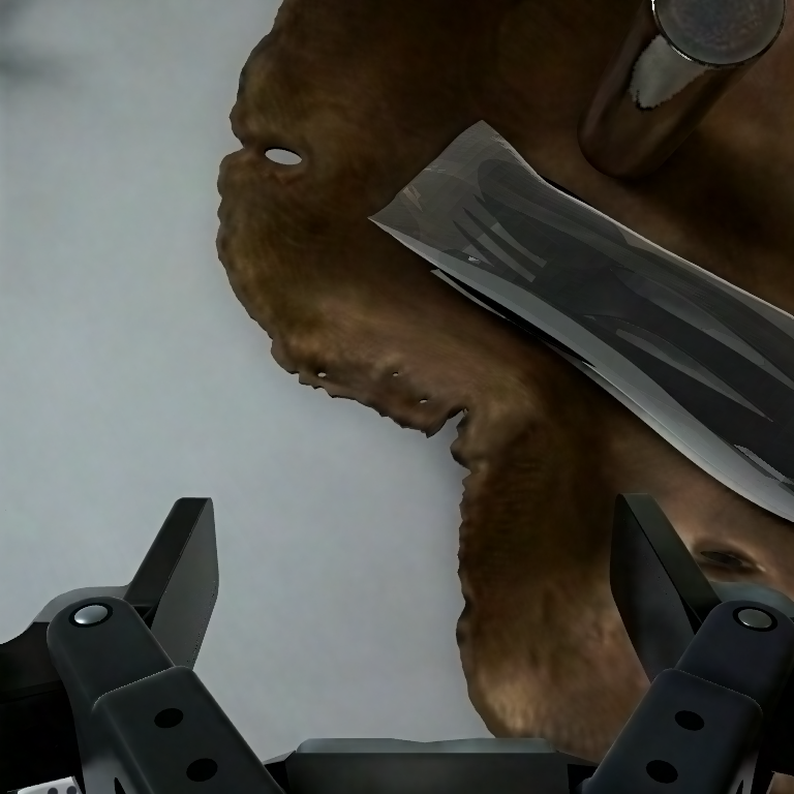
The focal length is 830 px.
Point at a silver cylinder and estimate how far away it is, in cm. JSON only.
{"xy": [699, 53], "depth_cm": 20.3}
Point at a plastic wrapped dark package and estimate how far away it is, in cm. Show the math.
Pixel: (690, 337)
Edges: (580, 369), (667, 250)
Apparent size = √((667 - 580)² + (369 - 250)²) = 147 px
Actual size ≈ 4.3 cm
Depth = focal length × actual size / apparent size = 830 × 4.3 / 147 = 24.3 cm
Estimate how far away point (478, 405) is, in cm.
22.4
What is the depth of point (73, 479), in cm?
26.9
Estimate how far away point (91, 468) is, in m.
0.270
